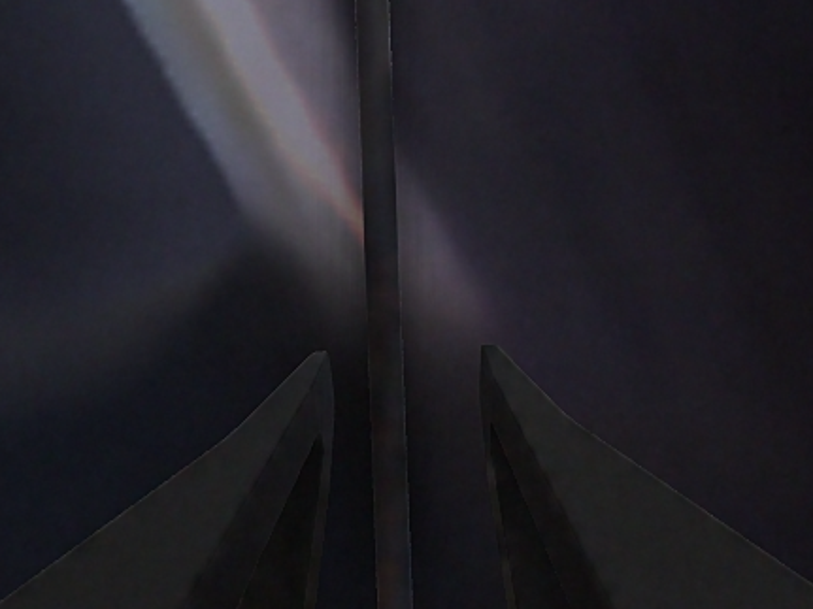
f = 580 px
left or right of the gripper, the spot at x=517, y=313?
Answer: right
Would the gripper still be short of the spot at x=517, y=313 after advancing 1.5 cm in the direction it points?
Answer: yes
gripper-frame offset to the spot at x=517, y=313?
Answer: right by 2.9 cm, down by 1.3 cm, forward by 3.6 cm
